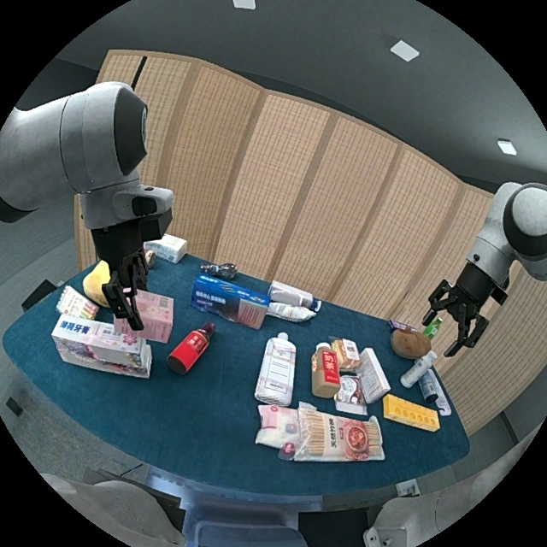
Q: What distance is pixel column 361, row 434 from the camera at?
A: 34.7 centimeters.
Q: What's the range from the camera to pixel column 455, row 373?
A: 84.9 centimeters.
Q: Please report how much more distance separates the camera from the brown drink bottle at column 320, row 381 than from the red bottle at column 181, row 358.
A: 6.2 centimeters.
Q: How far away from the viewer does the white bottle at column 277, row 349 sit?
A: 50.4 centimeters.
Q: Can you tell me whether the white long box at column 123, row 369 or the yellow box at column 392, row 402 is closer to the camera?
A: The white long box.
